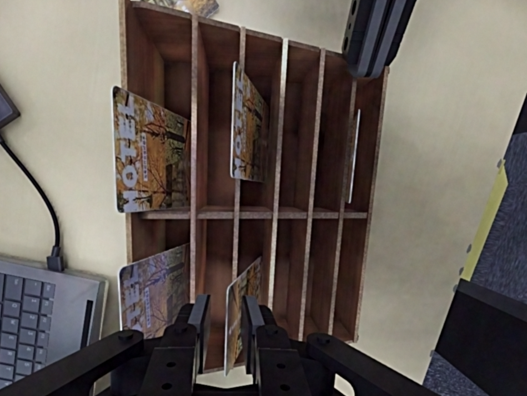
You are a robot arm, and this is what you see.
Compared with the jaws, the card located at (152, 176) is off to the left.
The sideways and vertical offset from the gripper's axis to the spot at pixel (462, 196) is 234 millimeters to the right and 57 millimeters up.
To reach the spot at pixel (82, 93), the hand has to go left.
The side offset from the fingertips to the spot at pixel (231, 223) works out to 4 millimeters to the right.
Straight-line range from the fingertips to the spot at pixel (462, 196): 281 millimeters.
